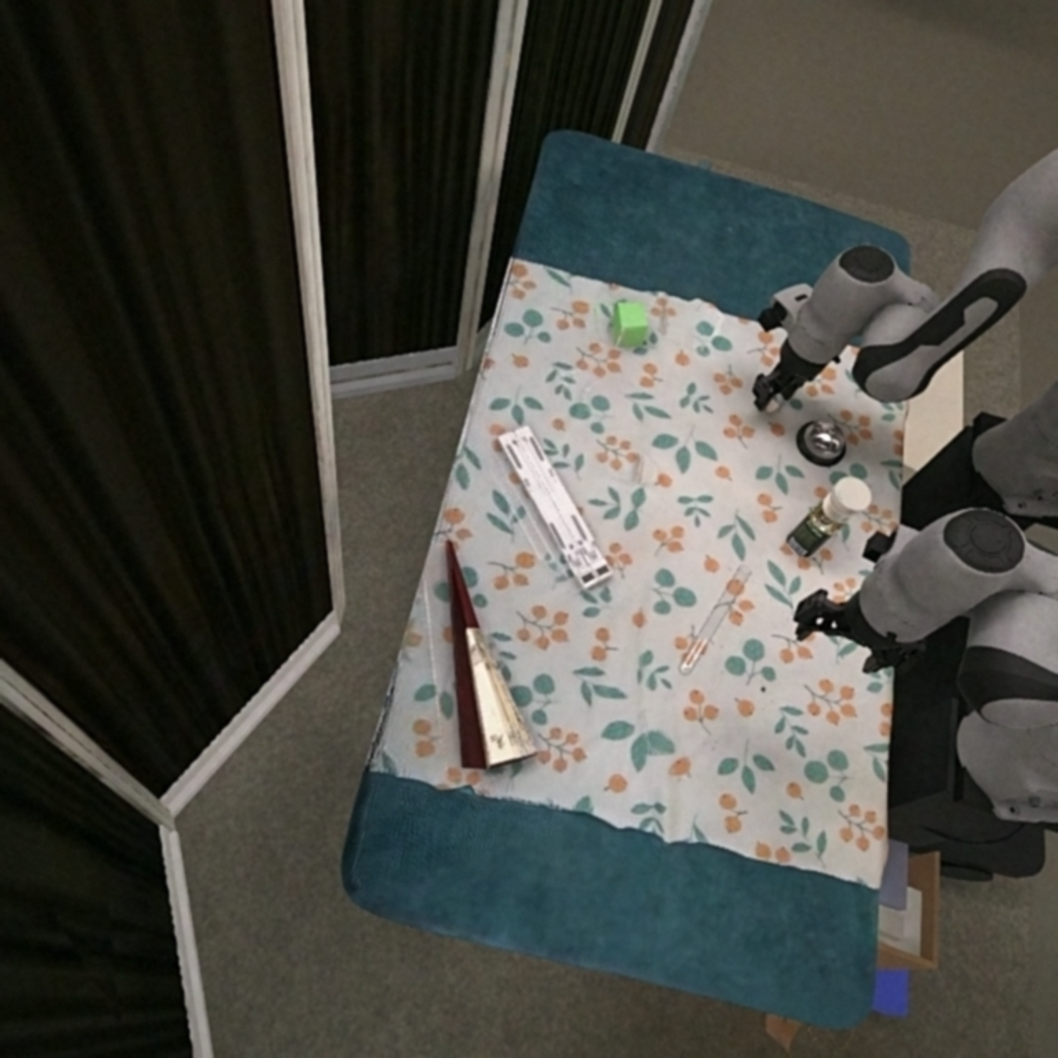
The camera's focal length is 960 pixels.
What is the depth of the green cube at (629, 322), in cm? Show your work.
True size ≈ 7.1 cm
Opposite edges: (629, 303), (629, 346)
Size in the image = 346 − 303 = 43 px
Depth = focal length × true size ÷ size in the image = 960 × 7.1 ÷ 43 = 158.5 cm
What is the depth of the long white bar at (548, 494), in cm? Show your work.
True size ≈ 27.3 cm
Opposite edges: (512, 431), (597, 581)
Size in the image = √((597 − 512)² + (581 − 431)²) = 172 px
Depth = focal length × true size ÷ size in the image = 960 × 27.3 ÷ 172 = 152.4 cm
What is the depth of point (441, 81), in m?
1.570
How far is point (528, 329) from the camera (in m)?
1.604
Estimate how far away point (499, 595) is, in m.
1.395
